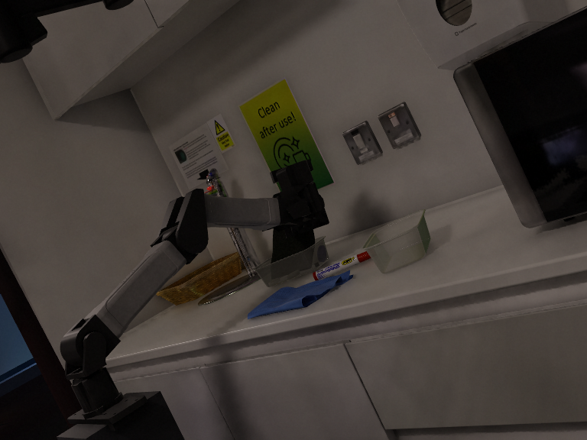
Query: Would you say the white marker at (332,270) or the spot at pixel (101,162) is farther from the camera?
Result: The spot at pixel (101,162) lies farther out.
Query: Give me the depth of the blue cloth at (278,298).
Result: 4.9 ft.
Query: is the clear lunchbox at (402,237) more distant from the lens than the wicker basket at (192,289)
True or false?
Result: false
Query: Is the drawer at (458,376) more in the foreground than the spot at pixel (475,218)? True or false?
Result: true
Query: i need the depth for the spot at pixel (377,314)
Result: The camera is 4.0 ft from the spot at pixel (377,314).
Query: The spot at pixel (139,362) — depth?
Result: Around 6.0 ft.
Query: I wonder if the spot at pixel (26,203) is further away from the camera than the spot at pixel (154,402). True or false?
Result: true
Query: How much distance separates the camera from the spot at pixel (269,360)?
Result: About 4.6 ft.
